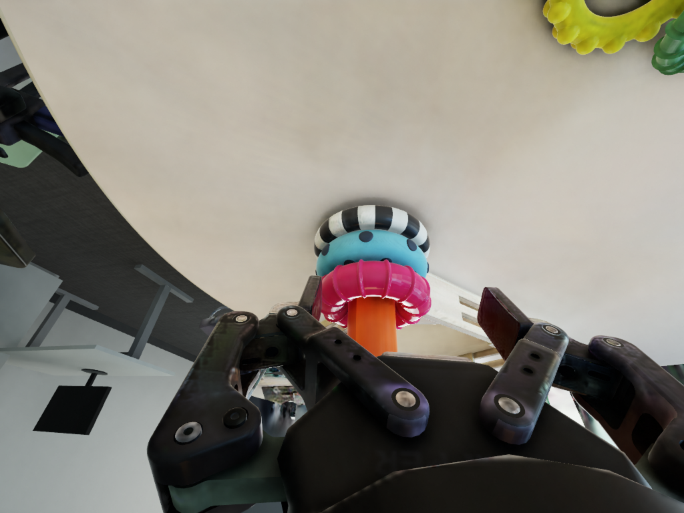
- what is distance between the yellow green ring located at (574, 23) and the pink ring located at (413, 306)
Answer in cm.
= 17.6
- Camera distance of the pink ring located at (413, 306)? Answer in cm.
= 22.2
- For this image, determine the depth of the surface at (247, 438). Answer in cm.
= 6.7
